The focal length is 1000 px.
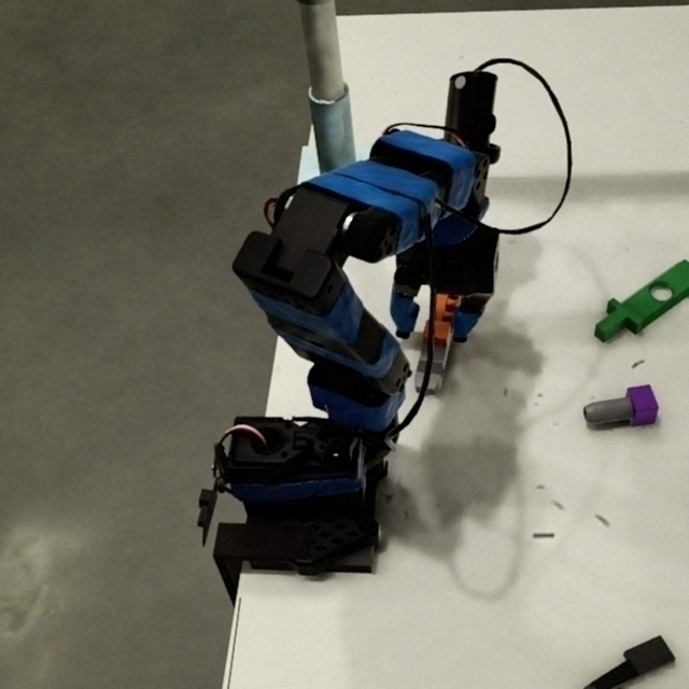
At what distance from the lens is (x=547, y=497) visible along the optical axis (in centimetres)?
66.3

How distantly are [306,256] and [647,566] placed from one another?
0.315 meters

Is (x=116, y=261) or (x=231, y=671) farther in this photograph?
(x=116, y=261)

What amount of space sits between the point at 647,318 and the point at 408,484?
224 mm

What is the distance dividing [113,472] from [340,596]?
3.368 ft

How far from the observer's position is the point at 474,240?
0.656 meters

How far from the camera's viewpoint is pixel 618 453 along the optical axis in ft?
2.229

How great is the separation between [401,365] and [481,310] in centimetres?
15.0

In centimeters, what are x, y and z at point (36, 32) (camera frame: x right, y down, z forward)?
(-73.5, -74.3, 239.1)

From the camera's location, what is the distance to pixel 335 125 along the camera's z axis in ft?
2.607

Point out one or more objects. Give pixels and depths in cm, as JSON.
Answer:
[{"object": "green bar", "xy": [635, 312], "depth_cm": 74.6}, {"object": "wedge", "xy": [638, 659], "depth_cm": 58.5}, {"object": "bushing", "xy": [637, 402], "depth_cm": 68.0}]

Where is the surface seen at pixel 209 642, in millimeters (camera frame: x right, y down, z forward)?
(-189, 416, 1400)

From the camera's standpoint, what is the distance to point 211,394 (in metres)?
1.670

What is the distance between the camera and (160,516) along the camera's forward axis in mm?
1533

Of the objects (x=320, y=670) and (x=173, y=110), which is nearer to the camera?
(x=320, y=670)

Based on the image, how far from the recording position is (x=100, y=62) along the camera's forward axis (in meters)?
2.290

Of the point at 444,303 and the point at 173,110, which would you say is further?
the point at 173,110

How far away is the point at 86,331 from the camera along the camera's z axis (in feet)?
5.850
